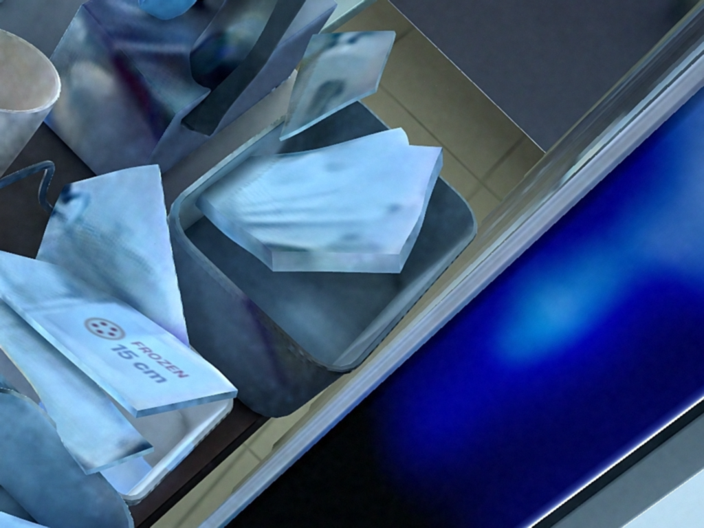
Seen from the camera, the spot at pixel column 534, row 480 lies at a depth of 17 inches.
From the lens, the flat rectangular packaging at pixel column 57, row 298 is about 34 inches away.
The spot at pixel column 47, row 236 has a depth from the camera of 35 inches.
The distance of the flat rectangular packaging at pixel column 57, row 298 from the spot at pixel column 113, row 239 is about 2 inches.
The direct distance between the spot at pixel column 628, row 372 and the spot at pixel column 188, row 509 works out to 61 inches.
The spot at pixel column 328, row 92 is at a depth of 41 inches.
